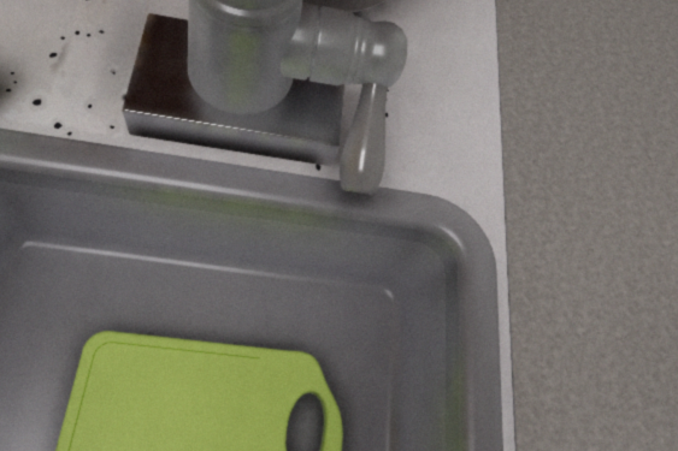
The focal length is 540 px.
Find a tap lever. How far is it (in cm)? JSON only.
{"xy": [357, 161], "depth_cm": 19.3}
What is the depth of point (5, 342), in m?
0.240
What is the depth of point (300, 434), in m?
0.245
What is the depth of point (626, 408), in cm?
73.4
